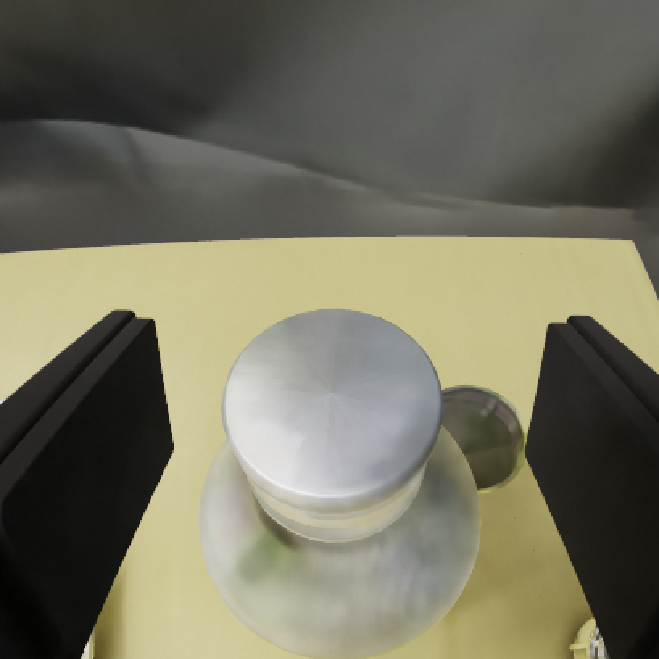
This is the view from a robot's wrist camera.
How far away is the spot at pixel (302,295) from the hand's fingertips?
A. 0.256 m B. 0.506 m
A.

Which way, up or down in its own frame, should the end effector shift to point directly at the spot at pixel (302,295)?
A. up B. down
B.

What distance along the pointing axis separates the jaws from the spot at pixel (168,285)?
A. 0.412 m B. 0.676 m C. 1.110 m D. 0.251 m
D.

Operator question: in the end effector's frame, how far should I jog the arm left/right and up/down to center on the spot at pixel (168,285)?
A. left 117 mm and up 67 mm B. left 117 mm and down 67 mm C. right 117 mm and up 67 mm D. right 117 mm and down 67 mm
B.

